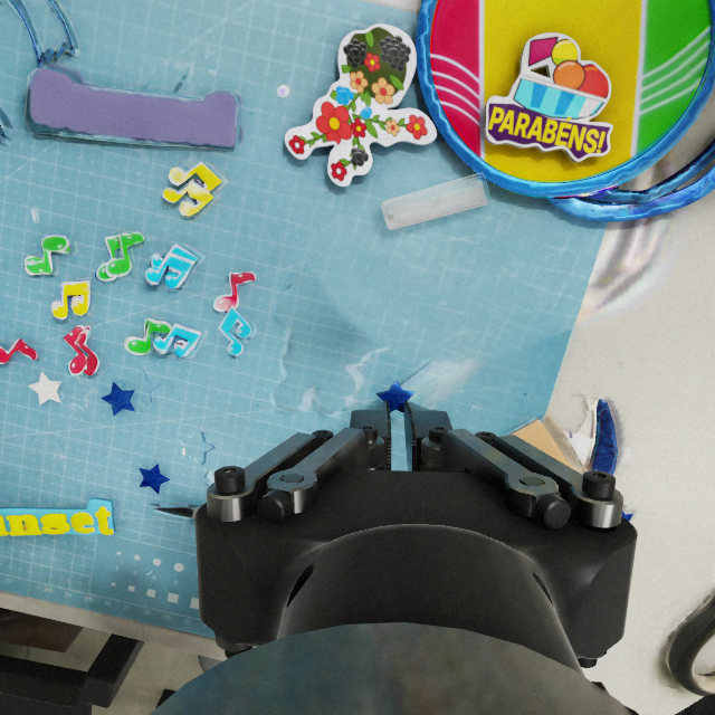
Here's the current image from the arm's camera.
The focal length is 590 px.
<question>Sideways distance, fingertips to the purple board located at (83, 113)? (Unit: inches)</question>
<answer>Should be 5.0 inches to the left.</answer>
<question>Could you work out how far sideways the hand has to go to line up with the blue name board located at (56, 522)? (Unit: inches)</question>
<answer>It comes to 6.3 inches to the left.</answer>
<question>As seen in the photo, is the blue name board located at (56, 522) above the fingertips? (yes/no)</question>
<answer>No.</answer>
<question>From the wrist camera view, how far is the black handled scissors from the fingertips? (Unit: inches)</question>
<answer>7.3 inches, roughly.</answer>
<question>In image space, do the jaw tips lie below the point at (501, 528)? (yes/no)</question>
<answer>No.</answer>
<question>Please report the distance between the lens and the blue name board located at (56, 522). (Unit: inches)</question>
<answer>11.1 inches.</answer>
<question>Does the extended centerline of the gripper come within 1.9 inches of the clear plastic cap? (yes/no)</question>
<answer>No.</answer>
